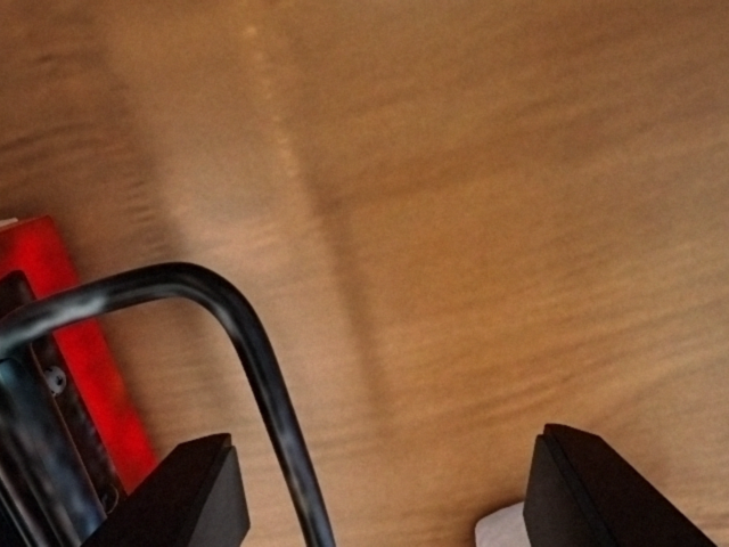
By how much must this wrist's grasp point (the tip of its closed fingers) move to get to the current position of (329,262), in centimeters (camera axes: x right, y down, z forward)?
(-1.4, -4.0, 4.6)

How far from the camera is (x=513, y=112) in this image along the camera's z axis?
122 mm

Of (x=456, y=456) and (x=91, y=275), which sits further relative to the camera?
(x=456, y=456)

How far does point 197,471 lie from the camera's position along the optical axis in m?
0.076

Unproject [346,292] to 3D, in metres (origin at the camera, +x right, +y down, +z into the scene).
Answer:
(-0.005, 0.006, 0.139)

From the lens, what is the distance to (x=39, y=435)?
10.2 centimetres

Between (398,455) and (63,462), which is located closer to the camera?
(63,462)

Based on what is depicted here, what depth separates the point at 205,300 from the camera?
0.093m

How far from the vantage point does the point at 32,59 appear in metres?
0.119

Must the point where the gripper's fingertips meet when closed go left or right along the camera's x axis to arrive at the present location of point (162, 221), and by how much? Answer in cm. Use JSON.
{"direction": "left", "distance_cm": 6.1}

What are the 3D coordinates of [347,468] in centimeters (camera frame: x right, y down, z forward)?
(-0.6, 6.7, 16.1)

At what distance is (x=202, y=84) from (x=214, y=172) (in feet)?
0.072

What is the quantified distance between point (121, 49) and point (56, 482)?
0.103 meters

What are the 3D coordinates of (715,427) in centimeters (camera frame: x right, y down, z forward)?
(11.5, 5.1, 15.4)

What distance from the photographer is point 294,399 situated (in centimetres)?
15.2

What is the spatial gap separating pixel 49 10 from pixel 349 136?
0.078m

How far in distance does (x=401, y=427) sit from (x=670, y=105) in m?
0.120

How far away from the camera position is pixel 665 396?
15.0 centimetres

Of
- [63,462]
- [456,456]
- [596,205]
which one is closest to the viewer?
[63,462]

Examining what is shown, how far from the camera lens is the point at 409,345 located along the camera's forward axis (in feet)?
0.476

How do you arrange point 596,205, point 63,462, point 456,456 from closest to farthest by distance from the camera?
point 63,462
point 596,205
point 456,456

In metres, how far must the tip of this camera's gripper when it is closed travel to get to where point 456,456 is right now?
0.078

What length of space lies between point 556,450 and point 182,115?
11.5cm

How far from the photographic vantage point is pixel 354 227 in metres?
0.132

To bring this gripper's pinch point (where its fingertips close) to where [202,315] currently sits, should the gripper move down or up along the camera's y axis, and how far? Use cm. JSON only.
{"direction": "up", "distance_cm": 2.4}

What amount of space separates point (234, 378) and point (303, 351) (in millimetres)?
24
